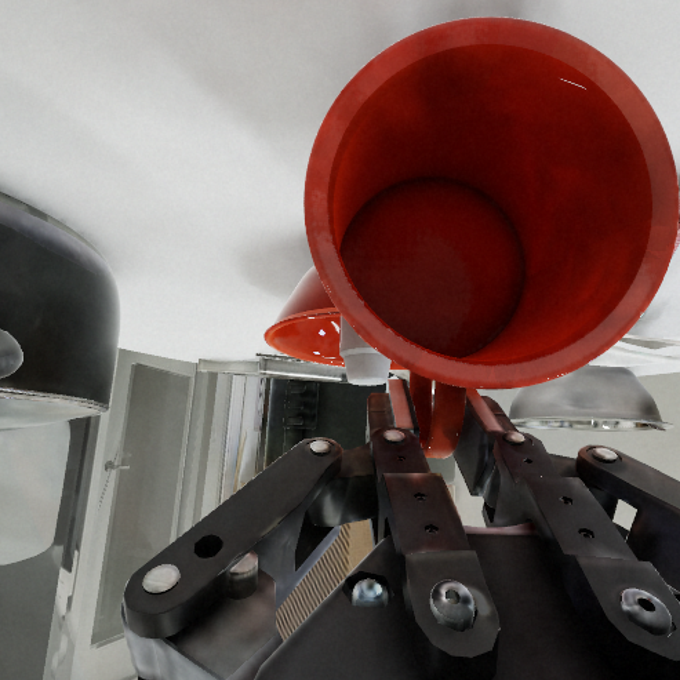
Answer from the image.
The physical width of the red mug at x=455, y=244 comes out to 0.092 m.
